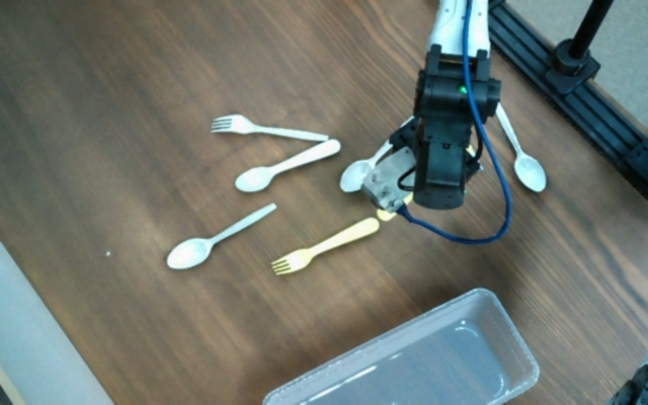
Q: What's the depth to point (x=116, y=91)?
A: Somewhere near 1.34 metres.
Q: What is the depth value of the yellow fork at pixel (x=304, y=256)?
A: Its depth is about 1.24 metres.
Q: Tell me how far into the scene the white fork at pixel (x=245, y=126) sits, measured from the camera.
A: 1.31 metres.
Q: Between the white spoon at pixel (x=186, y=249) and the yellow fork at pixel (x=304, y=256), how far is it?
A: ~0.16 metres
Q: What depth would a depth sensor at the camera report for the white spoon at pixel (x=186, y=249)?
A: That's 1.24 metres.
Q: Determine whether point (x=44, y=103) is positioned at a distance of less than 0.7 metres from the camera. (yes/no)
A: no
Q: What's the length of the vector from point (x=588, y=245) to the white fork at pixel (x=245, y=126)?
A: 0.50 metres
